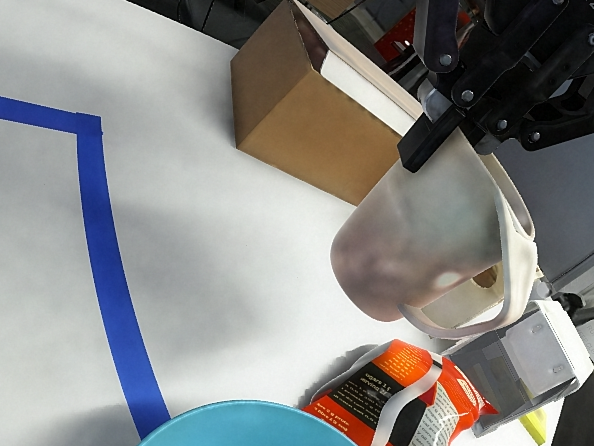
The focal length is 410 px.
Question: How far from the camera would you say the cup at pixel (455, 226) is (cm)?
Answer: Along the camera's viewing axis, the cup at pixel (455, 226) is 16.9 centimetres out.

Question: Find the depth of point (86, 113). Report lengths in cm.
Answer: The z-distance from the camera to point (86, 113) is 30.6 centimetres.

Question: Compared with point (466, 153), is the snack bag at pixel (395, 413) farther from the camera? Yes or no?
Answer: yes

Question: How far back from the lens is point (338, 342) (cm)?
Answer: The distance from the camera to point (338, 342) is 35.7 centimetres.

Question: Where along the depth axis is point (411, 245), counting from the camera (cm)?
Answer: Point (411, 245) appears at a camera distance of 18.3 centimetres.

